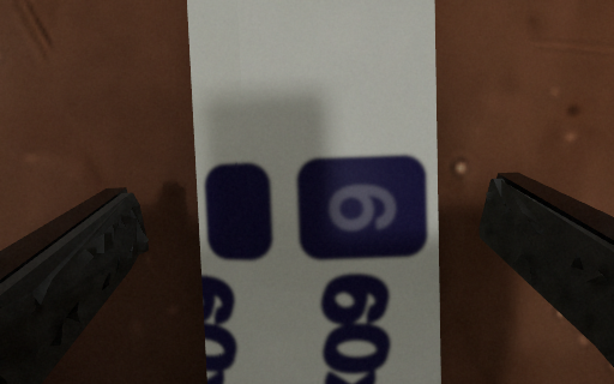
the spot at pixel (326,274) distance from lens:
0.07m.
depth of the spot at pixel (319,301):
0.07m.
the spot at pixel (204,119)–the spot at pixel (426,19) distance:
0.05m.
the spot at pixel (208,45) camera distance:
0.07m.
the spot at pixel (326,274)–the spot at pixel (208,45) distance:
0.06m.
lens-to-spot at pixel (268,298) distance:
0.07m.
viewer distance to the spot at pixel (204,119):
0.07m.
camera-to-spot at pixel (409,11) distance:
0.07m.
